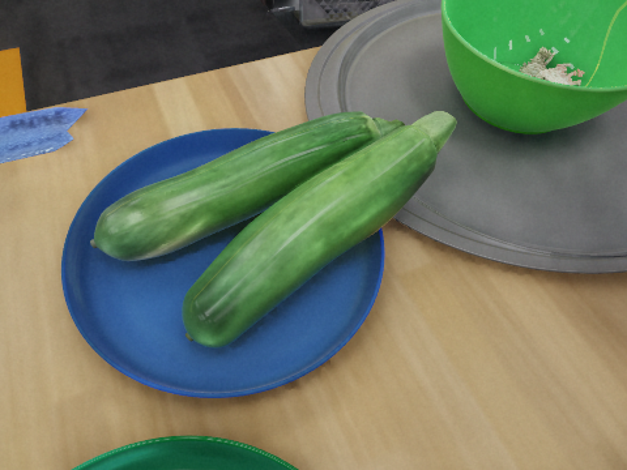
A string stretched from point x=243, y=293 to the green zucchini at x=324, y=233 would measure 2.0 inches.
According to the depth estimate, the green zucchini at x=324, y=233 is 9.4 inches from the camera.
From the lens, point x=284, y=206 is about 9.6 inches away.
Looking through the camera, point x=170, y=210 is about 9.9 inches away.
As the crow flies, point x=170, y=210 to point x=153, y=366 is 3.3 inches.
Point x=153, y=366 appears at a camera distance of 9.4 inches.
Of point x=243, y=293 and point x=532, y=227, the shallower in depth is point x=243, y=293.
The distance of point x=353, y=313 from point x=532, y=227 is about 5.6 inches.
